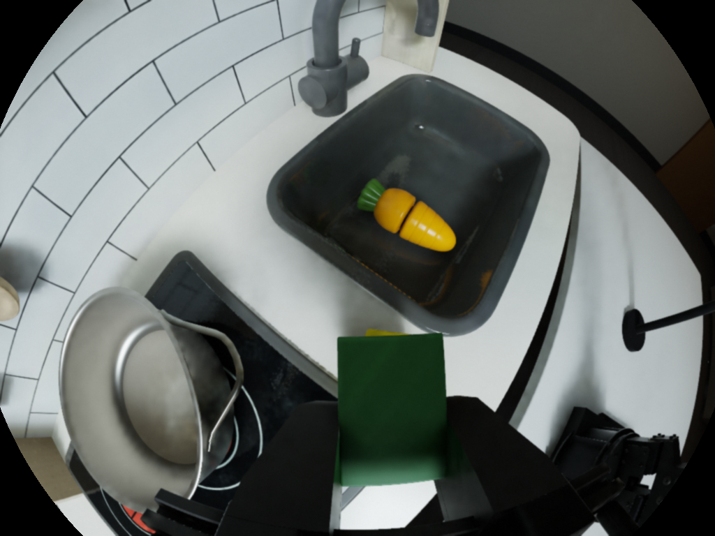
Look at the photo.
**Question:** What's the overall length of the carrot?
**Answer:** Around 3.5 inches

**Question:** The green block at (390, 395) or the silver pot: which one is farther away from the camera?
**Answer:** The silver pot

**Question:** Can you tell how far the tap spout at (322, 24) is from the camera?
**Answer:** Around 5.1 inches

